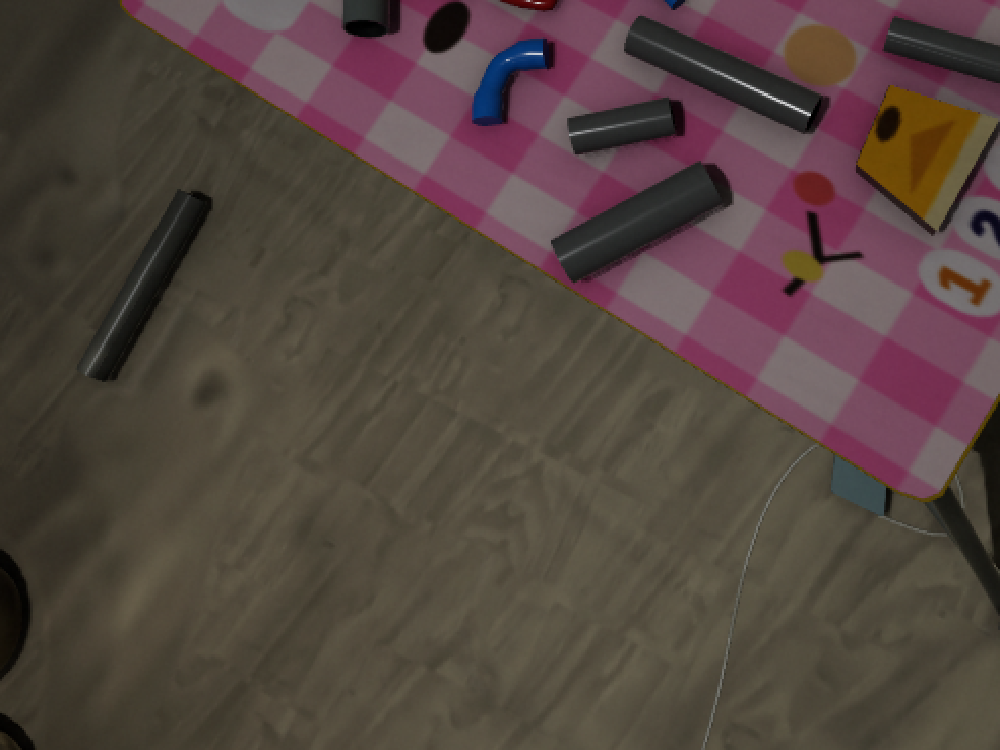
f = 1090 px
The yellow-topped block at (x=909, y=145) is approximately 6 cm in width.
